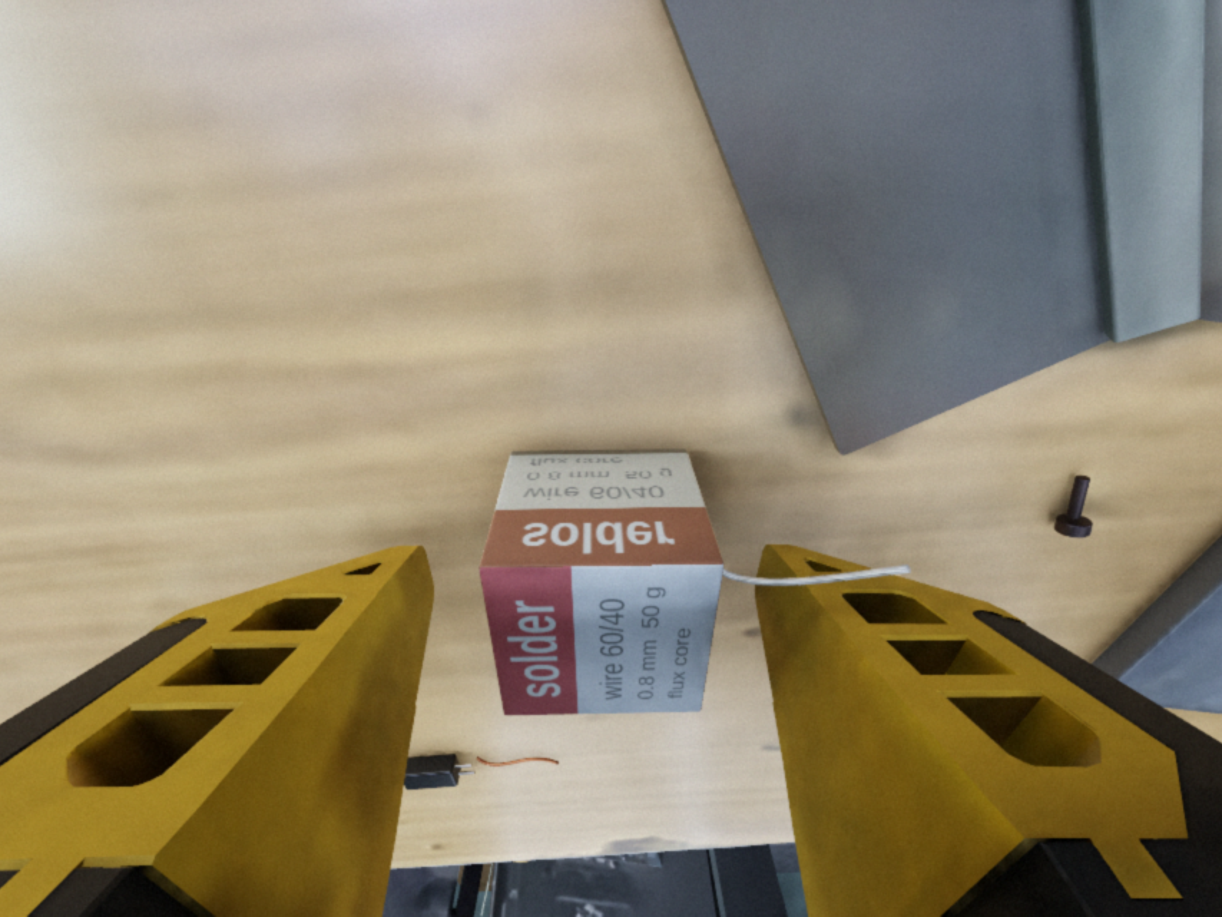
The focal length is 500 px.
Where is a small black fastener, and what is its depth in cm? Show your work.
Pixel: (1065, 525)
Opposite edges: (1073, 481), (1073, 537)
Size in the image = 537 - 481 = 56 px
True size ≈ 1.2 cm
Distance from the camera = focal length * true size / size in the image = 500 * 1.2 / 56 = 10.7 cm
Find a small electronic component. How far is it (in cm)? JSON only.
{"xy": [449, 765], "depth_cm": 15.0}
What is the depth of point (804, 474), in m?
0.10
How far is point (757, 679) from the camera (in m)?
0.14
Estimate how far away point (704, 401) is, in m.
0.10
